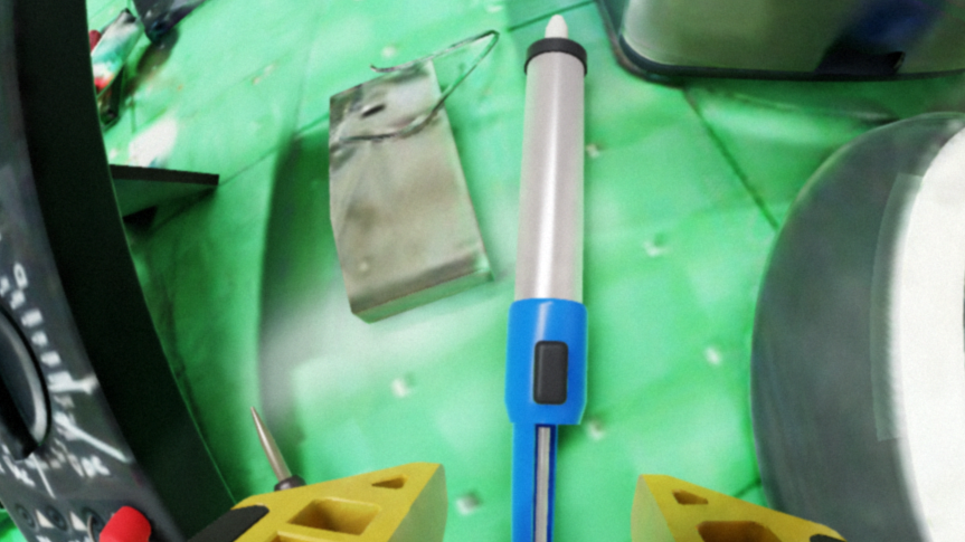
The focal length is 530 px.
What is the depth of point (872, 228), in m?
0.122
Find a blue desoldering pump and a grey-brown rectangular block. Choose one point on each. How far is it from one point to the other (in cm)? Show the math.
Blue desoldering pump: pixel (550, 325), depth ≈ 14.3 cm
Grey-brown rectangular block: pixel (433, 236), depth ≈ 15.5 cm
Gap across the image ≈ 4.4 cm
Depth gap = 15.5 - 14.3 = 1.2 cm
Total distance = √(gap across the image² + depth gap²) = √(4.4² + 1.2²) = 4.6 cm
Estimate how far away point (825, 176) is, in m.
0.153
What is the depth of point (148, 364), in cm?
11.0
